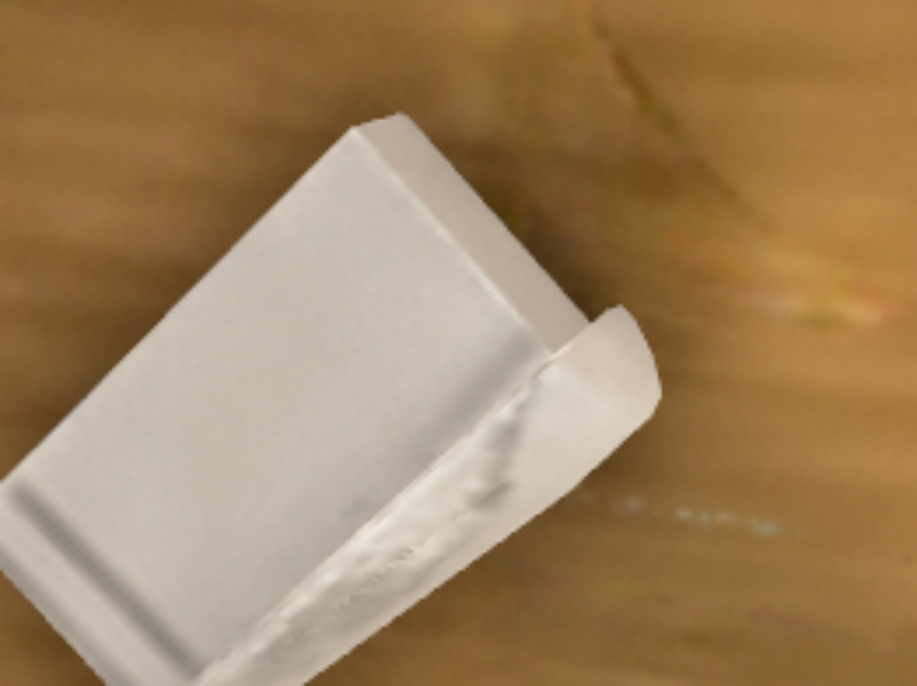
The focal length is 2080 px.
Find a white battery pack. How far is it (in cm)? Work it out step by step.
Pixel: (327, 376)
Endpoints: (98, 673), (522, 249)
Apparent size = √((522 - 98)² + (673 - 249)²) = 600 px
Physical size ≈ 5.1 cm
Depth = focal length · physical size / apparent size = 2080 · 5.1 / 600 = 17.7 cm
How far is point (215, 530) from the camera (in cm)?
17.1
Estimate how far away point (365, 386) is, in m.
0.165
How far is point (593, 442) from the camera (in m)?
0.162
